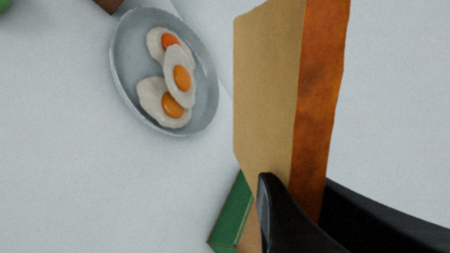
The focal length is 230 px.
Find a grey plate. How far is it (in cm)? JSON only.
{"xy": [124, 42], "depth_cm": 28.3}
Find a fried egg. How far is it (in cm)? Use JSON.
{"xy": [157, 104], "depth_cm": 28.6}
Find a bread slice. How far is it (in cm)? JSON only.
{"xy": [289, 93], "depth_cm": 8.7}
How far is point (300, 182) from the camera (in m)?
0.090
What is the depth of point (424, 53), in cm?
27.3
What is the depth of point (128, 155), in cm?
25.3
